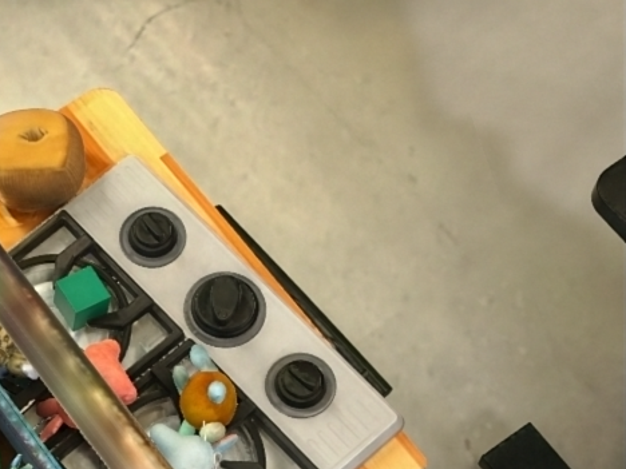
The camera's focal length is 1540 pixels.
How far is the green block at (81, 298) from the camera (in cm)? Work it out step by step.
True span ≈ 3.5 cm
Edge pixels: (68, 276), (93, 317)
Apparent span = √((93 − 68)² + (317 − 276)²) = 48 px
Depth = focal length × true span / apparent span = 1540 × 3.5 / 48 = 112.3 cm
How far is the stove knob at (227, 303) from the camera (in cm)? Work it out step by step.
True span ≈ 4.7 cm
Edge pixels: (201, 330), (247, 284)
Apparent span = √((247 − 201)² + (330 − 284)²) = 65 px
Depth = focal length × true span / apparent span = 1540 × 4.7 / 65 = 111.4 cm
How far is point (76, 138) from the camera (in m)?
1.15
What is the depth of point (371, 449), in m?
1.09
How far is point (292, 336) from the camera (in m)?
1.12
